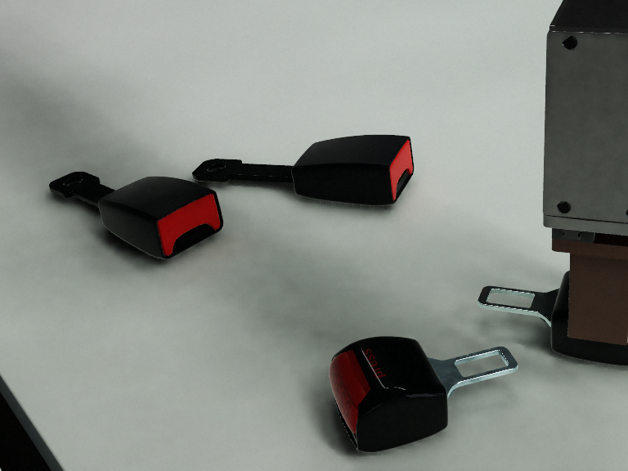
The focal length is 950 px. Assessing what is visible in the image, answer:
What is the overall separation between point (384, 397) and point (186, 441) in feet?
0.33

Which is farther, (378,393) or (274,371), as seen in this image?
(274,371)

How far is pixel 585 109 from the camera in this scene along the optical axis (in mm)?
352

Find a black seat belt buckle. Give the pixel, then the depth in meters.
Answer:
[332, 178], 0.628 meters

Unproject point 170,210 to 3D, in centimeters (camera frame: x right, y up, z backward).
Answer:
(-8.8, 1.5, -58.6)

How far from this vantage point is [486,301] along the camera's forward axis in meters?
0.50

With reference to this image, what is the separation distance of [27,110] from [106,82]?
81 millimetres

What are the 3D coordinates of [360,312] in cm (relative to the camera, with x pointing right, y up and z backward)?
(2.6, -4.3, -52.7)

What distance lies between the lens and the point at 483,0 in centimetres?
98.8

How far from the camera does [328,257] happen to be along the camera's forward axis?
0.58m

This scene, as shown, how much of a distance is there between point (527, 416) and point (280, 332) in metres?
0.15

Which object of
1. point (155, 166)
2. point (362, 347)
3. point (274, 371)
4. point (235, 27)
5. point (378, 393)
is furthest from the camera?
point (235, 27)

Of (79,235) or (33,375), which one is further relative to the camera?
(79,235)

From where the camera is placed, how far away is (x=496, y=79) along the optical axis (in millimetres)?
798

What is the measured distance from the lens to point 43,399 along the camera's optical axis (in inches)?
19.39

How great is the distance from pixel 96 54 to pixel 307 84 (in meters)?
0.26

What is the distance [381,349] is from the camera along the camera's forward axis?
0.45 meters

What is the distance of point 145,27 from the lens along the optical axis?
1.03 m
